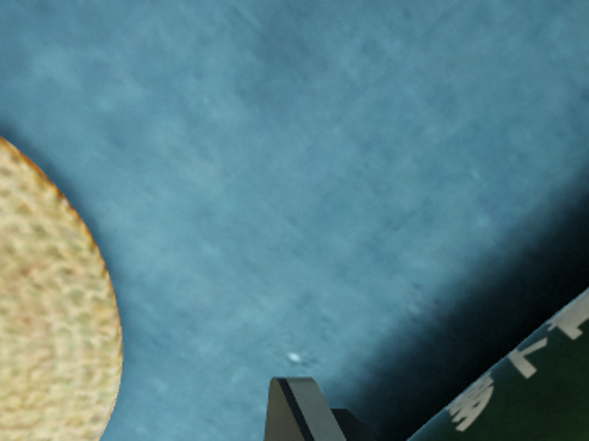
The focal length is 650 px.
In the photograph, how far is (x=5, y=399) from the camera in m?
0.189

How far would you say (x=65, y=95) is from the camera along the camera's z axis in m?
0.162

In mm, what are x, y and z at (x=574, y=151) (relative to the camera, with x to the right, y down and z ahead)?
(71, -22, 211)

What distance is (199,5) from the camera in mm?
163

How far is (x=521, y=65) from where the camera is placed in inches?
7.71

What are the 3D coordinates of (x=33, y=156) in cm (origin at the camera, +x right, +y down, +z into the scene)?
(-7.0, -1.6, 16.6)

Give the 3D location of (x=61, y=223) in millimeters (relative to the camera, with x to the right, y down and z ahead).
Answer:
(-62, 2, 169)

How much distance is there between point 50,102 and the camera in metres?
0.161

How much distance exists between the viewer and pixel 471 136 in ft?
0.659

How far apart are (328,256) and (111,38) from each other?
8.9 centimetres

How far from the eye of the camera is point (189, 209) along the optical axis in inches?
7.34

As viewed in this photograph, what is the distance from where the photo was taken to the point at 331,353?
0.720ft

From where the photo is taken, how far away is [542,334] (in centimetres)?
21.1
